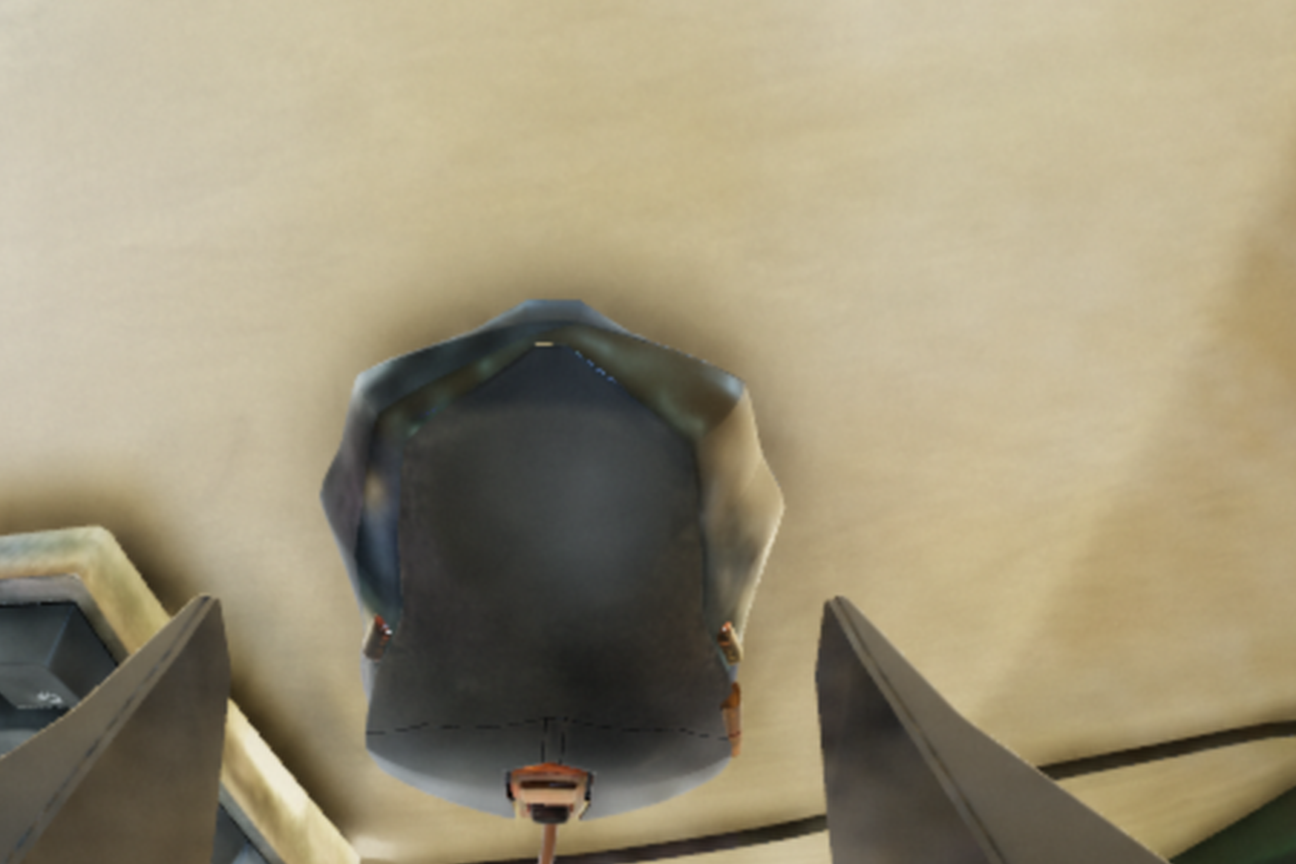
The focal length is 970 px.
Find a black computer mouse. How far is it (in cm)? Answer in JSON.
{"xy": [563, 655], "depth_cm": 12.4}
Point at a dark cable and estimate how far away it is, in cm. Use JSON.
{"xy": [1211, 738], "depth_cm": 20.3}
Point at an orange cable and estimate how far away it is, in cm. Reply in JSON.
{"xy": [551, 842], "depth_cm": 21.3}
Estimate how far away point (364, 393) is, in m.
0.128
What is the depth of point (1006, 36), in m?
0.102
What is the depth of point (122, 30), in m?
0.105
